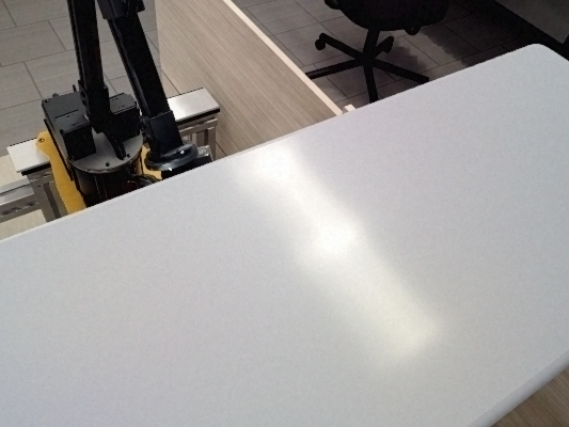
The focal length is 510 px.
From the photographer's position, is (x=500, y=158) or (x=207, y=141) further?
(x=207, y=141)

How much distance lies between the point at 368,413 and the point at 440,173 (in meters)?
0.117

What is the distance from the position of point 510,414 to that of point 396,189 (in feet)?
1.321

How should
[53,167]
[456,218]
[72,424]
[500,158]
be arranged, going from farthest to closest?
[53,167], [500,158], [456,218], [72,424]

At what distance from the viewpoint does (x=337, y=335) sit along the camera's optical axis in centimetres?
17.6

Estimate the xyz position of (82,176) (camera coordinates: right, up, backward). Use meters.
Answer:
(-0.253, 0.046, -0.625)

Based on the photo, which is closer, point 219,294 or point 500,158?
point 219,294

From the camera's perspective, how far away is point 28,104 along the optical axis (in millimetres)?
2187

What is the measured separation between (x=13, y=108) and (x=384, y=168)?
2.329 m

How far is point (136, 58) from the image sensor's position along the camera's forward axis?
0.404 meters

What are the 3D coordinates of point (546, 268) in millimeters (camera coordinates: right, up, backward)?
(103, -22, -204)

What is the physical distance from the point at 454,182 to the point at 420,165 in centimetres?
1.6

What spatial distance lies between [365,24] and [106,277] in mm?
2046

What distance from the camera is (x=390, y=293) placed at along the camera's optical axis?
0.189 meters

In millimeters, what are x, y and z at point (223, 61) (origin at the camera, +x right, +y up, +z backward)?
(-95, 237, -784)

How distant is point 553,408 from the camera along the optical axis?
1.517 ft

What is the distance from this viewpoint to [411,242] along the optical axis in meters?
0.205

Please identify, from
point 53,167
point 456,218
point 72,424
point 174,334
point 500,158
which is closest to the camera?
point 72,424

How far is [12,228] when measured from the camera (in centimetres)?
91.4

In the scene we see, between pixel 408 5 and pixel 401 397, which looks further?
pixel 408 5

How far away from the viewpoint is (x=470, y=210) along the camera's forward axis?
220mm

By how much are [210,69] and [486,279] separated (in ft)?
2.370

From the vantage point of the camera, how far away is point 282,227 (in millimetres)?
203
